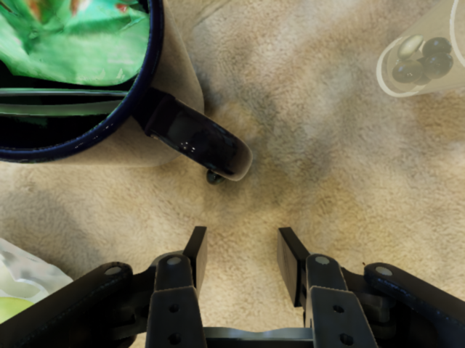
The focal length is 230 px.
depth to the surface at (231, 222): 16 centimeters
hand lateral shift for the surface at (306, 74): right: 4 centimeters
forward reach from the fingertips to the surface at (250, 171): 3 centimeters
the surface at (306, 74) ahead of fingertips along the tool axis: 4 centimeters
